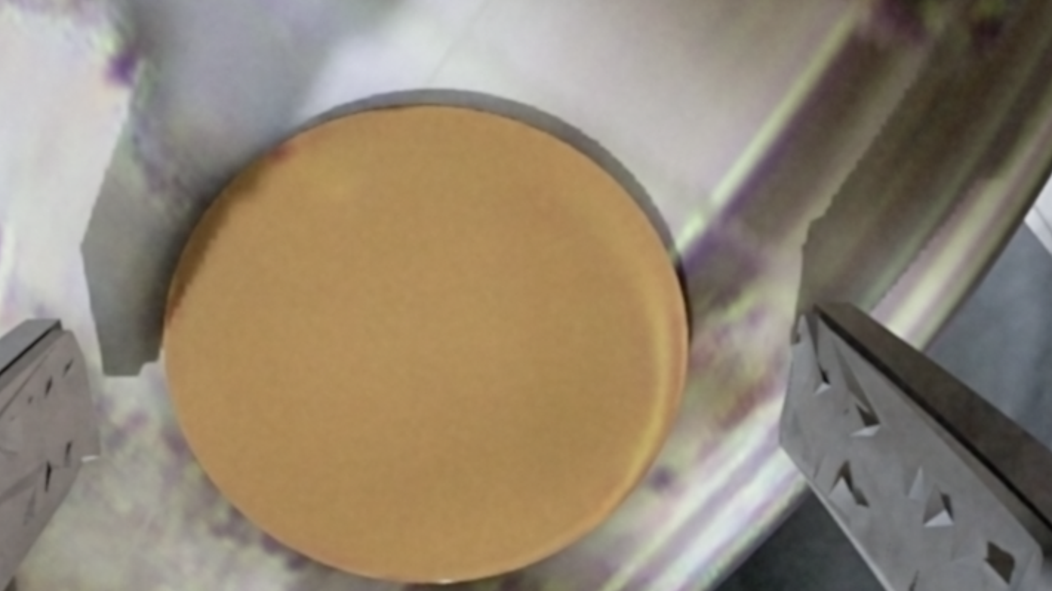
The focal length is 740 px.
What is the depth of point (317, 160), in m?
0.069
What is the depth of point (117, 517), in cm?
8.9
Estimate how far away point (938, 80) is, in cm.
6.6
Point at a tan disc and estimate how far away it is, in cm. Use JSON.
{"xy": [461, 267], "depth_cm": 7.3}
